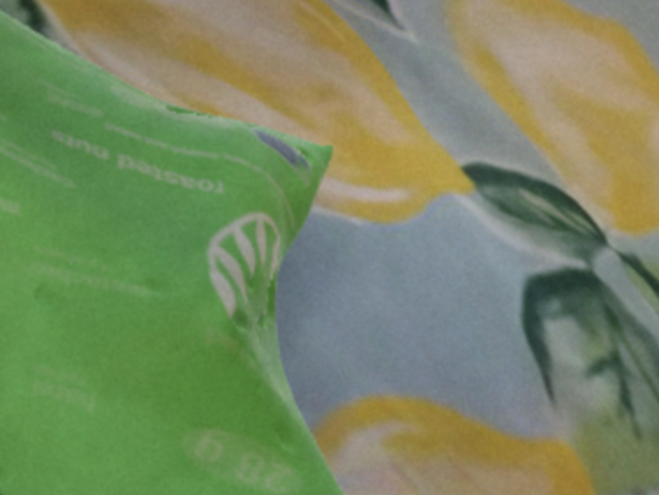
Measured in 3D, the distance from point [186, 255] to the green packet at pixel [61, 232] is 2 cm.
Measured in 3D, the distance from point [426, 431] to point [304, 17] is 10 cm.
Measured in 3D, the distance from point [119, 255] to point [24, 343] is 2 cm.
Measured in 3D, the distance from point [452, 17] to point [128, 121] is 15 cm.
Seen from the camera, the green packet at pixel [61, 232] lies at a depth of 40 cm.
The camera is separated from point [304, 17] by 52 cm.
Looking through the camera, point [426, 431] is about 46 cm away.
